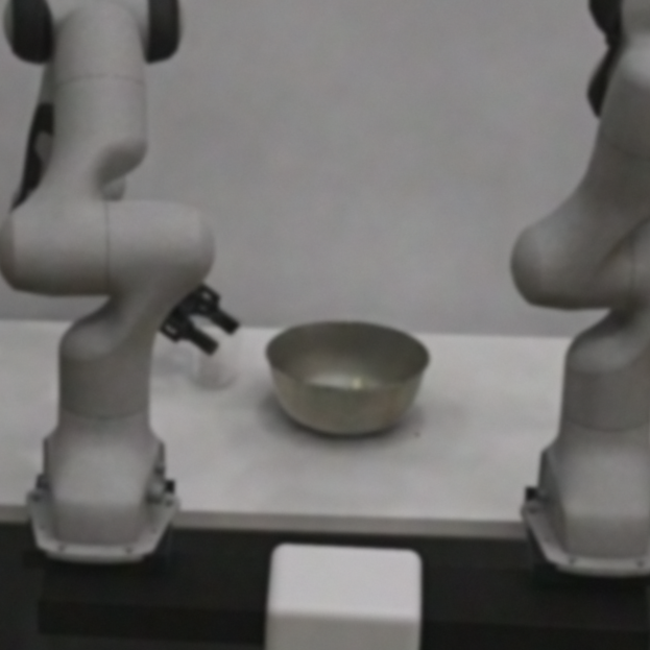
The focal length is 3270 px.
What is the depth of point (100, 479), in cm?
385.6
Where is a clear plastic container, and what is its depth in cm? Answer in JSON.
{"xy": [231, 347], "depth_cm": 437.5}
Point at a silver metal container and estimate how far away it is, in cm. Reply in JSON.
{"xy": [330, 347], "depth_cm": 439.3}
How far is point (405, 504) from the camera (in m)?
4.108
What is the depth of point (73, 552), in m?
3.845
